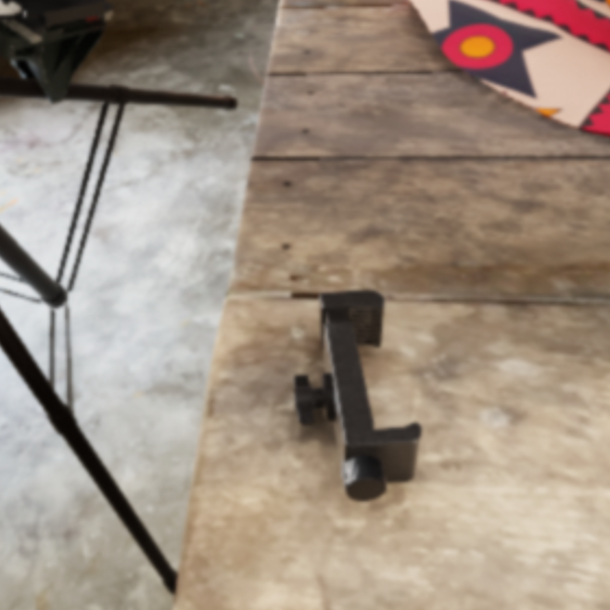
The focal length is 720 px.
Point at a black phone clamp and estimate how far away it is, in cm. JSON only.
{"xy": [348, 415], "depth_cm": 30.5}
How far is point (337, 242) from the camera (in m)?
0.450
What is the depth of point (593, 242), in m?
0.438
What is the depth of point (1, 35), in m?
0.447
